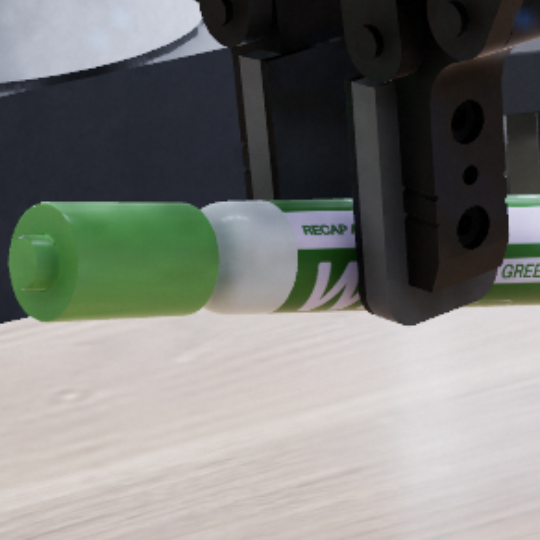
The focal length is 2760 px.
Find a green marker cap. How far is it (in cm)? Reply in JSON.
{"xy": [104, 252], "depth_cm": 37.3}
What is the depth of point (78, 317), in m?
0.375
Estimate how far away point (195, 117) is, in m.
0.977
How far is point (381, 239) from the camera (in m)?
0.397
